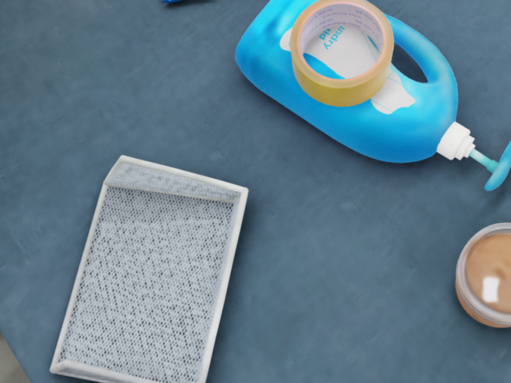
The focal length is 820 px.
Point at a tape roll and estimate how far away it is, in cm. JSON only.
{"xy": [366, 18], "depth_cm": 78.6}
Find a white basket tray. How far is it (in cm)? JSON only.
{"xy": [182, 237], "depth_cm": 82.9}
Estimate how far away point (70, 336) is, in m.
0.804
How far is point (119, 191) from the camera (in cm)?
85.3
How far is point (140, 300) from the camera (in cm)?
81.0
